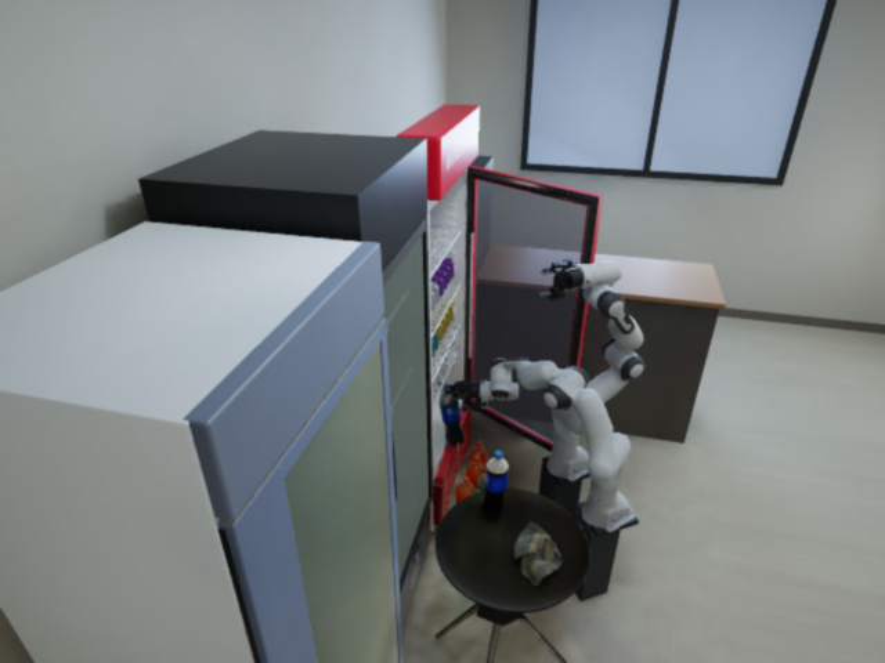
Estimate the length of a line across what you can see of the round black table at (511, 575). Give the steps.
Physical size ≈ 48.9 cm
Endpoints: (444, 575), (585, 575)
Size in pixels = 585 − 444 = 141 px
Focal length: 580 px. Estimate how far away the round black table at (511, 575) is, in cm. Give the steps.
Distance = focal length × physical size ÷ size in pixels = 580 × 48.9 ÷ 141 = 201.1 cm
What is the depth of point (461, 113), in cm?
229.0
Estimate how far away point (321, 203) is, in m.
1.38
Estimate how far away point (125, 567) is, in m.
1.02
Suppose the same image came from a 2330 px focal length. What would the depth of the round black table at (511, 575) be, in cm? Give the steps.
Distance = focal length × physical size ÷ size in pixels = 2330 × 48.9 ÷ 141 = 808.1 cm
